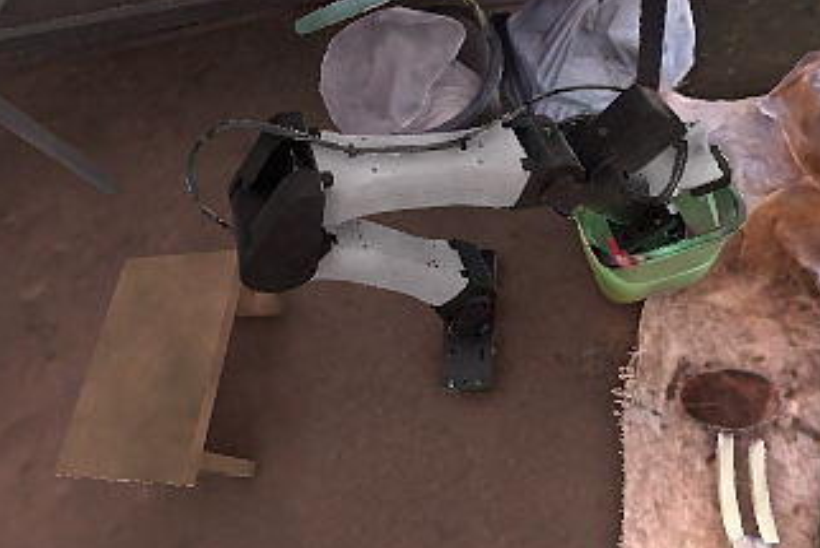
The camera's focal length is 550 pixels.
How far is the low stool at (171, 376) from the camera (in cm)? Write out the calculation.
Physical span ~ 29.9 cm
Opposite edges: (152, 481), (195, 252)
Span in pixels = sqrt((195 - 152)**2 + (481 - 252)**2) = 233 px
Depth = focal length * physical span / span in pixels = 550 * 29.9 / 233 = 70.6 cm
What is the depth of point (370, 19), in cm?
67.1
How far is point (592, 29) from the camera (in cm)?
75.6
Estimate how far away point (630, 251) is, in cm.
60.6
